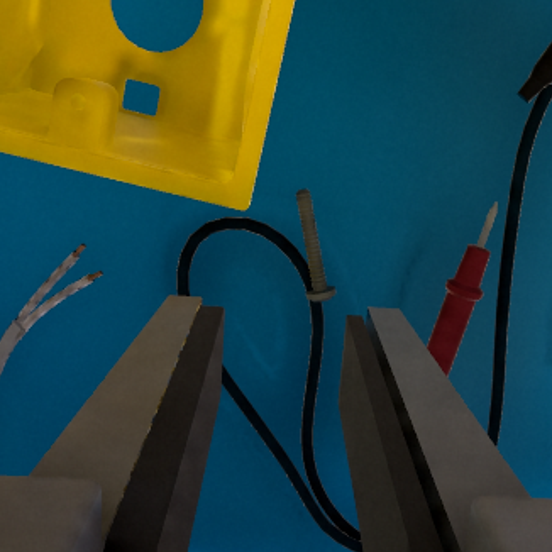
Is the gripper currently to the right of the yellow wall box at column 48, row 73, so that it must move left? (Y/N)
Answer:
Y
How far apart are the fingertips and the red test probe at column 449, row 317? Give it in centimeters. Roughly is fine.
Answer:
9
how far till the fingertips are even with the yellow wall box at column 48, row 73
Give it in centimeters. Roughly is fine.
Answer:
9
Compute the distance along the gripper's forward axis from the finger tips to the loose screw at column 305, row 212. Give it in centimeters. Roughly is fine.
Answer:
9
